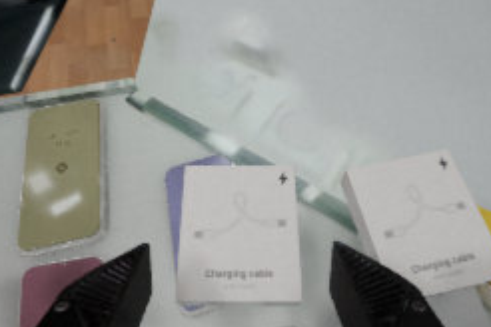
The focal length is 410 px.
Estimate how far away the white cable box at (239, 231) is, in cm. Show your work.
Actual size ≈ 8.0 cm
Opposite edges: (239, 165), (239, 305)
Apparent size = 305 − 165 = 140 px
Depth = focal length × actual size ÷ apparent size = 410 × 8.0 ÷ 140 = 23.4 cm
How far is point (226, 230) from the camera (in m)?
0.233
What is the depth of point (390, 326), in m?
0.138
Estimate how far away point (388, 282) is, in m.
0.161
